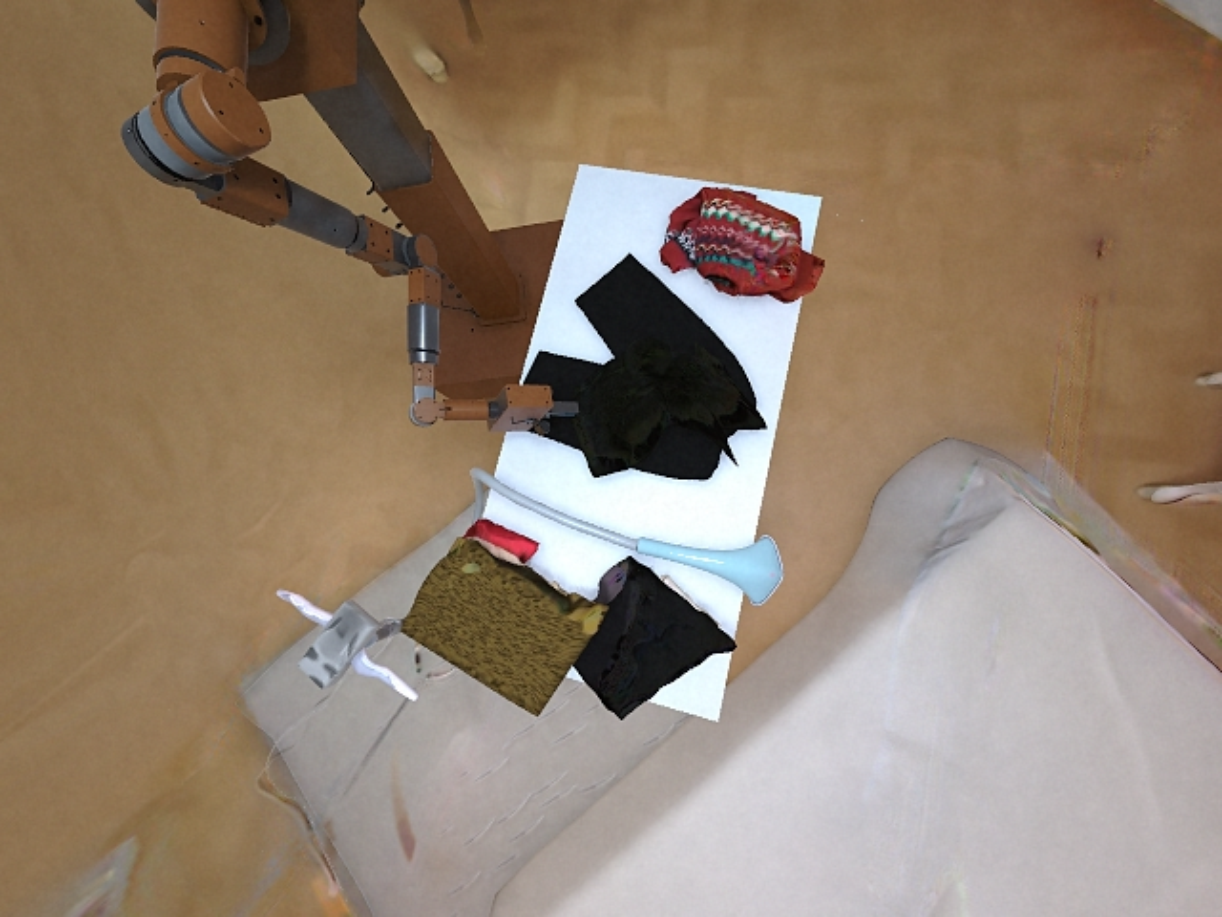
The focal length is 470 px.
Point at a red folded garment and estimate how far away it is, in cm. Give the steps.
Location: (493, 532)
Edges: (472, 526), (534, 553)
Size in the image = √((534 - 472)² + (553 - 526)²) = 68 px
Physical size ≈ 14.9 cm
Depth = focal length × physical size / size in the image = 470 × 14.9 / 68 = 103.0 cm
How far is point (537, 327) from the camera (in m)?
1.15
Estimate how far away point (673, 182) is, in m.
1.17
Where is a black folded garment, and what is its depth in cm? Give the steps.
Location: (625, 642)
Edges: (591, 689), (683, 597)
Size in the image = √((683 - 591)² + (689 - 597)²) = 130 px
Physical size ≈ 24.9 cm
Depth = focal length × physical size / size in the image = 470 × 24.9 / 130 = 90.0 cm
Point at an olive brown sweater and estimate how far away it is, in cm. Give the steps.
Location: (527, 635)
Edges: (428, 575), (574, 663)
Size in the image = √((574 - 428)² + (663 - 575)²) = 170 px
Physical size ≈ 33.1 cm
Depth = focal length × physical size / size in the image = 470 × 33.1 / 170 = 91.5 cm
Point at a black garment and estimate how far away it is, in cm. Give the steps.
Location: (653, 384)
Edges: (578, 410), (744, 396)
Size in the image = √((744 - 578)² + (410 - 396)²) = 167 px
Physical size ≈ 35.1 cm
Depth = focal length × physical size / size in the image = 470 × 35.1 / 167 = 98.8 cm
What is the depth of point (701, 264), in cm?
106.6
